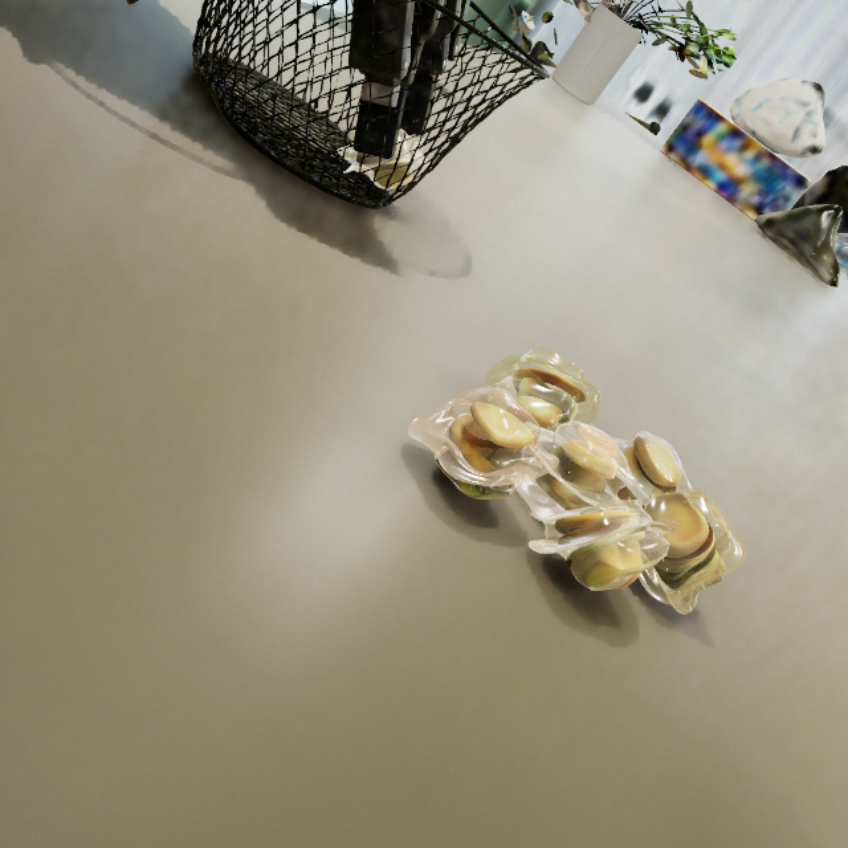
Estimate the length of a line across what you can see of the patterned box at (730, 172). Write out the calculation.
Real size ≈ 10.0 cm
Edge pixels: (716, 192), (755, 140)
Size in the image = √((755 − 716)² + (192 − 140)²) = 65 px
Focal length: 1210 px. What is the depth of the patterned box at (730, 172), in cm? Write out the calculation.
Distance = focal length × real size / size in the image = 1210 × 10.0 / 65 = 186.2 cm
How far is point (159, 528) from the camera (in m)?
0.297
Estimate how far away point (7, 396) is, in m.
0.304
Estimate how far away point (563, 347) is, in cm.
65.5
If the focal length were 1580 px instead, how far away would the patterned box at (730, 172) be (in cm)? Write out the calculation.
Distance = focal length × real size / size in the image = 1580 × 10.0 / 65 = 243.1 cm
